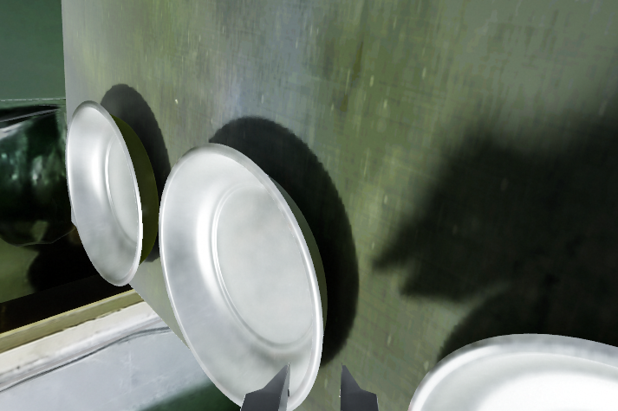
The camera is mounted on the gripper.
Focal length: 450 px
nearer to end effector the spot at x=263, y=344 vs the steel plate near x=108, y=221: spot at x=263, y=344
nearer to end effector the spot at x=163, y=215 vs the spot at x=255, y=350: spot at x=255, y=350
L/R of the large steel plate near x=233, y=327 w.r.t. gripper: left
depth at the large steel plate near x=233, y=327 (centimeters): 32
